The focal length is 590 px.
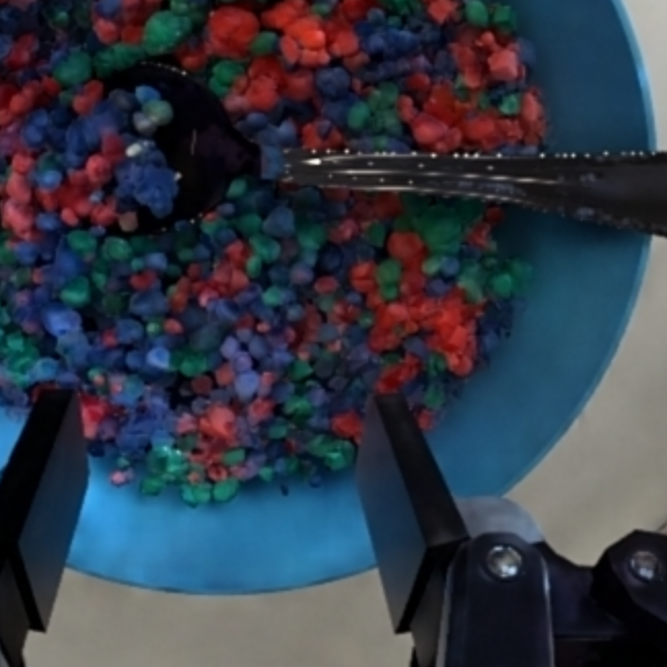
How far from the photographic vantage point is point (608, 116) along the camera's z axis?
10.6 centimetres

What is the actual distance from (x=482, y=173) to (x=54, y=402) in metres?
0.087

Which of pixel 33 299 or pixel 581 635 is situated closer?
pixel 581 635

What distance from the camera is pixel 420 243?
139 millimetres

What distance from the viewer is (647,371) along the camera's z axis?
215 mm

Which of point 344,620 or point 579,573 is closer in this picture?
point 579,573

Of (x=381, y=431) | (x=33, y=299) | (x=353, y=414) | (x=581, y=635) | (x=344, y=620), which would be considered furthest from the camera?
(x=344, y=620)

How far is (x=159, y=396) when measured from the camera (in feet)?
0.465

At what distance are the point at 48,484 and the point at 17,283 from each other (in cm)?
7.0

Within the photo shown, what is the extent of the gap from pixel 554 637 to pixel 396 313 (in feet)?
0.297

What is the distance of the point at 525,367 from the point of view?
5.38 inches

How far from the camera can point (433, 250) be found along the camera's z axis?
13.7cm

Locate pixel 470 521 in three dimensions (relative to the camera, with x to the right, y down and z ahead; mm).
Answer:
(20, 27, 78)

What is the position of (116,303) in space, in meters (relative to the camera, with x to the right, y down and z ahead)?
(-0.052, -0.006, 0.135)

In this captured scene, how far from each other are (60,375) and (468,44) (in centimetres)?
12.5

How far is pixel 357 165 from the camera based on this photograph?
108 millimetres

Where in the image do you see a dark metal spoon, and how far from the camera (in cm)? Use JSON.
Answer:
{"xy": [661, 202], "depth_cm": 10.1}

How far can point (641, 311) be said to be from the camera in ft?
0.659
